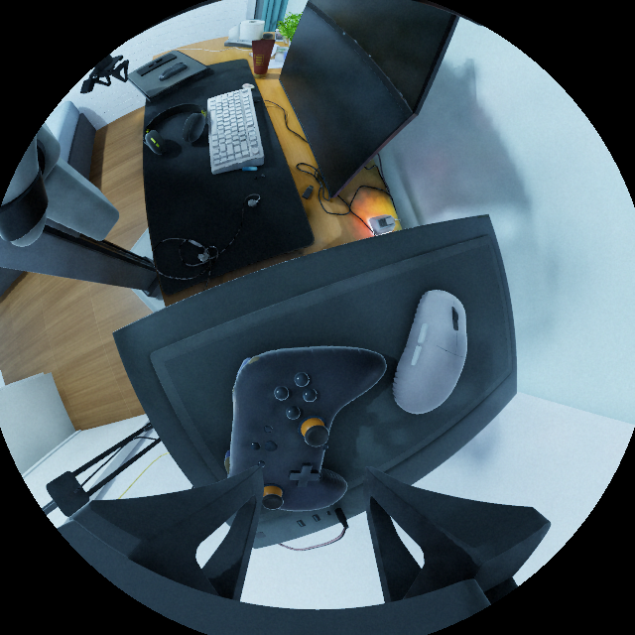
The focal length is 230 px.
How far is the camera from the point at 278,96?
19.82 inches

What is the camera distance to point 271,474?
130 mm

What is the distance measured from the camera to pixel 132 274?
66.0 centimetres

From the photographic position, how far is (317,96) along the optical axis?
0.38 meters

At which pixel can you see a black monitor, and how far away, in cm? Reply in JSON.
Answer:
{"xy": [345, 118], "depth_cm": 35.0}

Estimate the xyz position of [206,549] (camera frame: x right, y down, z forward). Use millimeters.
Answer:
(-222, 465, 257)

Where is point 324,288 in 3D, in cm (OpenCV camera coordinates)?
(0.6, -2.3, 17.7)

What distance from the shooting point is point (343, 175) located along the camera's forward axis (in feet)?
1.47

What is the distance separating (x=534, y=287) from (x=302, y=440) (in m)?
0.53

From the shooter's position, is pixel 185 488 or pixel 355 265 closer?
pixel 355 265

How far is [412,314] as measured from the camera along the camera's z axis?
7.79 inches

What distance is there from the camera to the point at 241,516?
0.204 feet

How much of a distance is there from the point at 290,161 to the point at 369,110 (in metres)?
0.30

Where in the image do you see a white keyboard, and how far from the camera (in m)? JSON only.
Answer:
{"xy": [225, 133], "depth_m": 0.446}

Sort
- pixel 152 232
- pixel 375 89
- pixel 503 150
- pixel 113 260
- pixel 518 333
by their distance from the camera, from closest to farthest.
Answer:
pixel 375 89 < pixel 503 150 < pixel 518 333 < pixel 152 232 < pixel 113 260

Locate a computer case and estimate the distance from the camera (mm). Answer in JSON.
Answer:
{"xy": [361, 251], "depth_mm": 186}

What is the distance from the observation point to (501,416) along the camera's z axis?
391mm

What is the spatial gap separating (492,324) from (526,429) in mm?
335

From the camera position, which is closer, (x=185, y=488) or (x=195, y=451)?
(x=195, y=451)

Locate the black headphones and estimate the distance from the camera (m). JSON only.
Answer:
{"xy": [197, 125], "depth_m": 0.401}

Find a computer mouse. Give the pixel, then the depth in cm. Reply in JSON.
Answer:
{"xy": [438, 325], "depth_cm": 17.4}

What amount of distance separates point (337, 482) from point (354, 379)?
3.89 inches

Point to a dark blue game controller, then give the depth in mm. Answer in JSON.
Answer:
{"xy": [283, 403], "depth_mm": 131}
